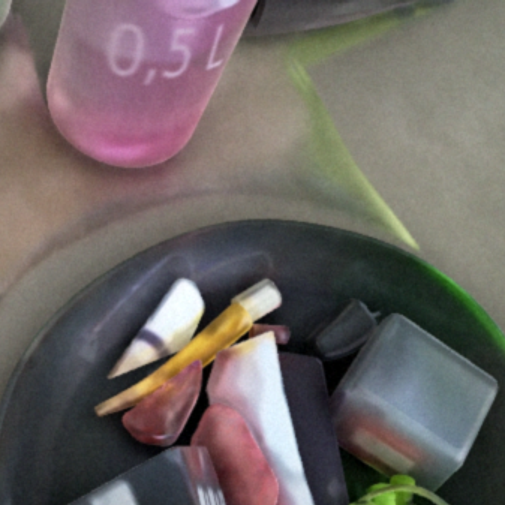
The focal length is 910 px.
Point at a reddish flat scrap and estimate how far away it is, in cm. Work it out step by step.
Pixel: (233, 456)
Opposite edges: (219, 482), (265, 457)
Apparent span = √((265 - 219)² + (482 - 457)²) = 52 px
Actual span ≈ 1.8 cm
Distance = focal length × actual span / apparent span = 910 × 1.8 / 52 = 31.5 cm
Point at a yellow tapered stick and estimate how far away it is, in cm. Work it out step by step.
Pixel: (233, 330)
Opposite edges: (119, 410), (277, 286)
Apparent span = √((277 - 119)² + (410 - 286)²) = 201 px
Actual span ≈ 8.0 cm
Distance = focal length × actual span / apparent span = 910 × 8.0 / 201 = 36.2 cm
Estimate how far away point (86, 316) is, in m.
0.330
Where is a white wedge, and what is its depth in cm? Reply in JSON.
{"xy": [186, 298], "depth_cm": 35.4}
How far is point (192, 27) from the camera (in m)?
0.305
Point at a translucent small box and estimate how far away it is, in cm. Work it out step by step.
Pixel: (379, 421)
Opposite edges: (350, 367), (470, 446)
Apparent span = √((470 - 350)² + (446 - 367)²) = 144 px
Actual span ≈ 5.7 cm
Distance = focal length × actual span / apparent span = 910 × 5.7 / 144 = 36.0 cm
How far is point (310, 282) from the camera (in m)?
0.392
